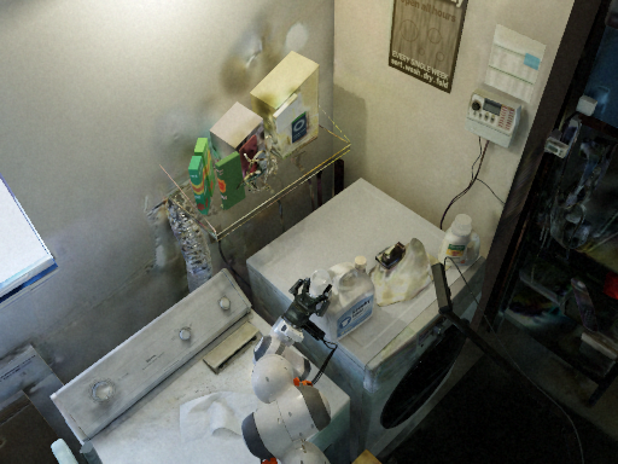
**Estimate the real-world distance between the dark box at <392, 256> and the washing machine door at <435, 357>. Measure in m. Tell me briefly.**
0.42m

**Is the clear measuring cup at <324, 279> farther from the camera than the dark box at <392, 256>?**
No

**Let me know the depth of the spot at <79, 227>. Measure in m. Tell me briefly.**
It's roughly 1.86m from the lens.

